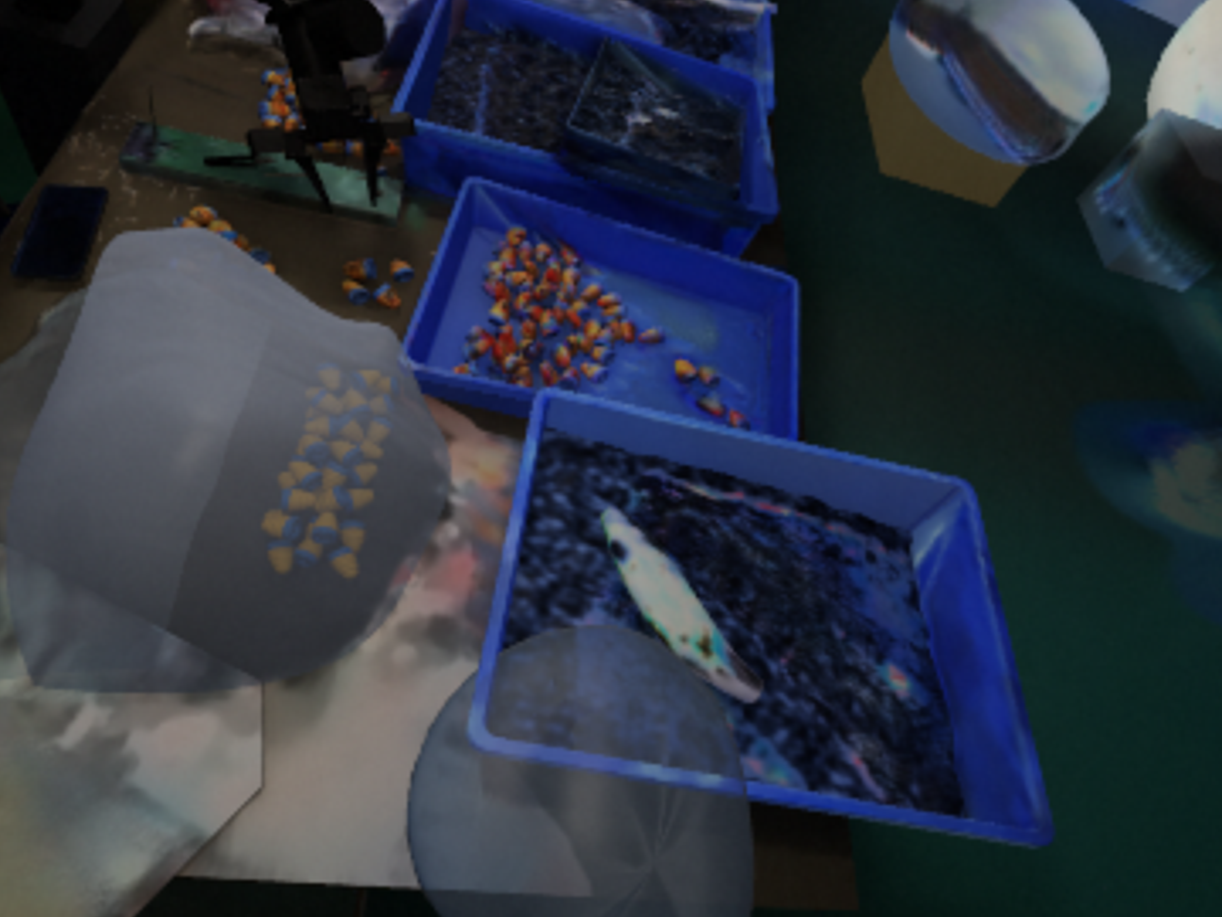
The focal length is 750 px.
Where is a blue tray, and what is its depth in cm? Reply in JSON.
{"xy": [728, 331], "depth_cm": 112.8}
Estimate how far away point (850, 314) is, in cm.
234.9
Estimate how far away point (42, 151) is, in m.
1.188
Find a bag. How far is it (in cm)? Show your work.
Position in the image: (534, 826)
Opposite edges: (438, 713), (753, 909)
Size in pixels = √((753 - 438)² + (909 - 713)²) = 371 px
Physical size ≈ 30.2 cm
Distance = focal length × physical size / size in pixels = 750 × 30.2 / 371 = 61.1 cm
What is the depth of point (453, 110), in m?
1.151
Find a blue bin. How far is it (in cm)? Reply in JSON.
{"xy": [972, 653], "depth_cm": 87.1}
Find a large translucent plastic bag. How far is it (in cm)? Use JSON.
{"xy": [181, 426], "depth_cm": 61.4}
